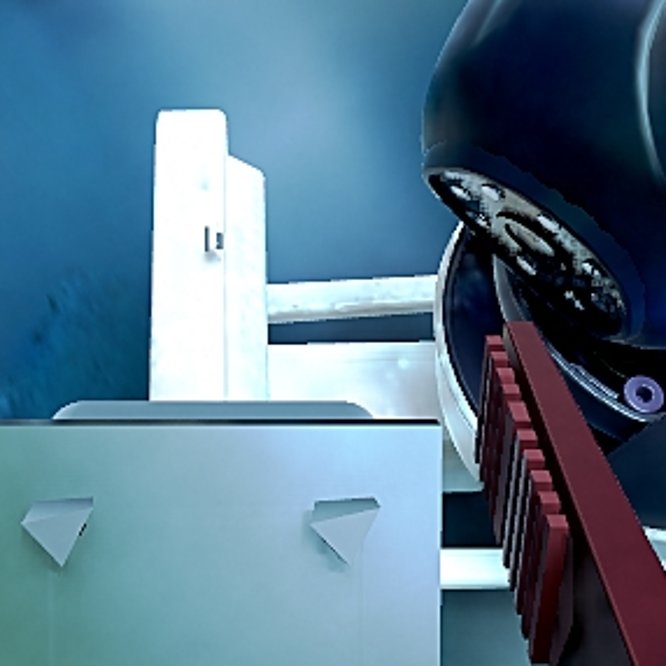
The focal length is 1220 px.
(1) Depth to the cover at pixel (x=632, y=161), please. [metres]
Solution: 0.226m
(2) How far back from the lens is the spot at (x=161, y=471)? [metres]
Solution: 0.070m
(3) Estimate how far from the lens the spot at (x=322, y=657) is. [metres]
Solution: 0.072m
